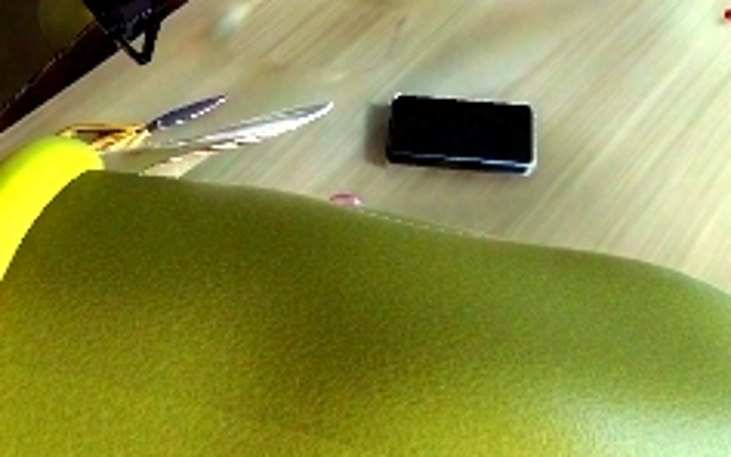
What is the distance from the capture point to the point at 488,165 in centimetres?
108.3

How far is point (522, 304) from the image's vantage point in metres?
0.667

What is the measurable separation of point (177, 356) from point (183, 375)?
0.040ft

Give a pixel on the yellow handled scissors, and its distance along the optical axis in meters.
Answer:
(124, 134), 1.094 meters

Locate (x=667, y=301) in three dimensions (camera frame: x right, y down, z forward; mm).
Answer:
(209, 51, 733)

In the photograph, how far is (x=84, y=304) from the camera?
61.0cm

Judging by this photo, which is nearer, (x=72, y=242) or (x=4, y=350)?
(x=4, y=350)

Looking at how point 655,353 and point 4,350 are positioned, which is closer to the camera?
point 4,350

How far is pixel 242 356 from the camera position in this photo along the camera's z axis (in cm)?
59.9

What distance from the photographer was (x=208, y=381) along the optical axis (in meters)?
0.590

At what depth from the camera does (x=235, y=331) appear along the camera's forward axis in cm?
60.7

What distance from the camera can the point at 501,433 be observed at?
58.3 cm

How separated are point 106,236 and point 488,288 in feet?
0.827

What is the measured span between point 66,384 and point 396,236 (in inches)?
9.46

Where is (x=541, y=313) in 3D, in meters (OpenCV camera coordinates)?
(0.112, 0.055, 0.666)

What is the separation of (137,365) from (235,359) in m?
0.059

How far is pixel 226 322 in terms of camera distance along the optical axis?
61.0cm
